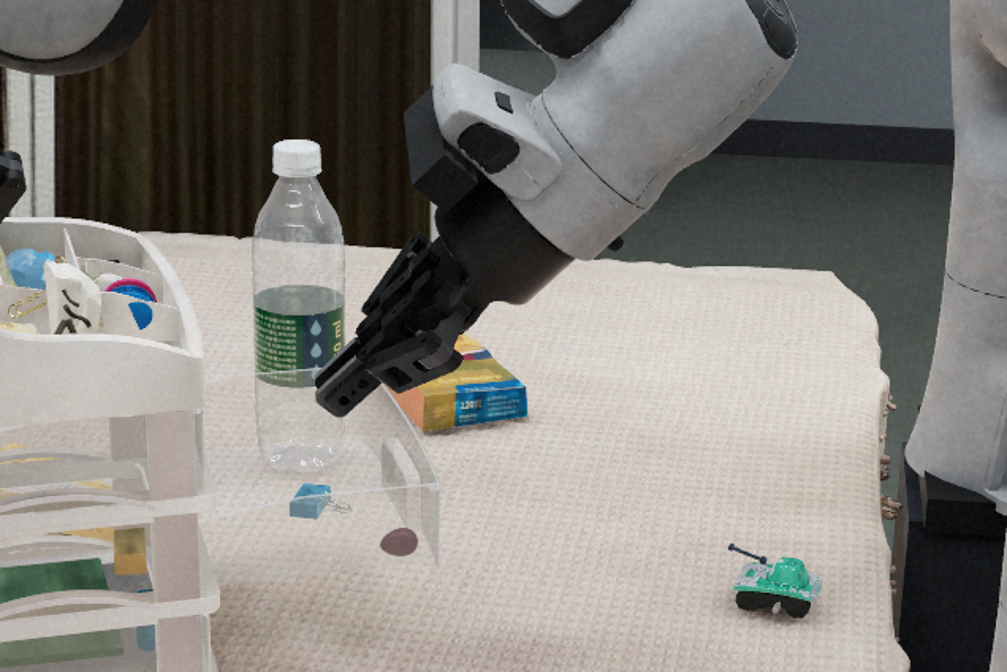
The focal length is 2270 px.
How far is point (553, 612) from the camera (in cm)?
140.1
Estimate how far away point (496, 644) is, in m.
1.359
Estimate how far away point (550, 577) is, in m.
1.445
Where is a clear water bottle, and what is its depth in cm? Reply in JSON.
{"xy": [296, 268], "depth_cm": 151.3}
